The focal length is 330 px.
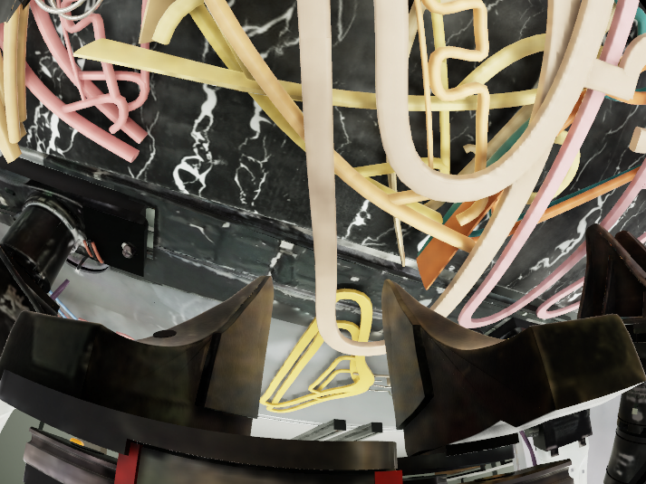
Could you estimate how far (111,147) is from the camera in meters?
0.183

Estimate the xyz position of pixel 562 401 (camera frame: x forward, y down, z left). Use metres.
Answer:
(0.029, 0.020, -0.029)

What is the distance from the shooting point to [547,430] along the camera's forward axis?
281 millimetres

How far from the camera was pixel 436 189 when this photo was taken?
0.142 meters

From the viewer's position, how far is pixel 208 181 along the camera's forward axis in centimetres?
23.0

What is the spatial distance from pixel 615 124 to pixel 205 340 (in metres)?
0.303

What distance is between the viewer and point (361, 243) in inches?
10.73

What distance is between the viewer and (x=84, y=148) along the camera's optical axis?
0.669 feet

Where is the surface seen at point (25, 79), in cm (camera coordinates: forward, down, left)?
(13.9, -11.2, 20.7)

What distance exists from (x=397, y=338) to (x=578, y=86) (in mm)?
132

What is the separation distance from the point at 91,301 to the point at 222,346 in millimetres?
403

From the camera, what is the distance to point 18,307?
0.477 ft

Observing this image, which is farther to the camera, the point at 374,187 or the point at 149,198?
the point at 149,198

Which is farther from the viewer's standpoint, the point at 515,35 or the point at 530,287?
the point at 530,287

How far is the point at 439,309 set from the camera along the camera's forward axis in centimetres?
20.0

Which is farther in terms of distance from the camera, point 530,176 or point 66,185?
point 66,185

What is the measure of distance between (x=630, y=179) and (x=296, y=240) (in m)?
0.283

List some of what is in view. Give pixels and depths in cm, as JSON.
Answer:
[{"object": "yellow hanger", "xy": [181, 68], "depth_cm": 12.1}, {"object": "coral hanger", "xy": [89, 131], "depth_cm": 17.4}, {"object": "light orange hanger", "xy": [482, 117], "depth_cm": 13.3}, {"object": "mustard hanger", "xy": [368, 377], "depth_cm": 44.3}]
